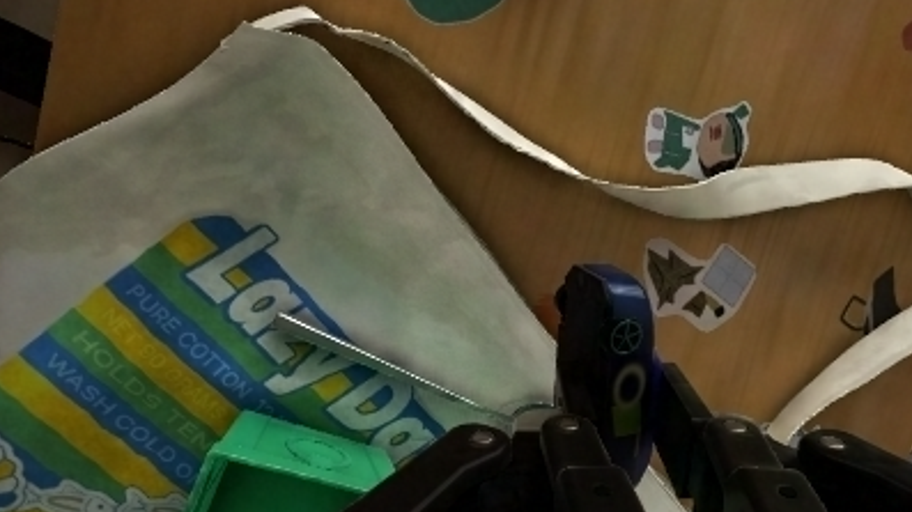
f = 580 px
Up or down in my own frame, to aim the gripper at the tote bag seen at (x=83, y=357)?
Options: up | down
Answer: down
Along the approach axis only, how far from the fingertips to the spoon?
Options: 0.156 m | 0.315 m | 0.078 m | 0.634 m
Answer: 0.078 m
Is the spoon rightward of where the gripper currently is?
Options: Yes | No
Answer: No
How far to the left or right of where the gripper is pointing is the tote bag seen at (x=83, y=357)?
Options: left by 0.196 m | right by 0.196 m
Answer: left by 0.196 m
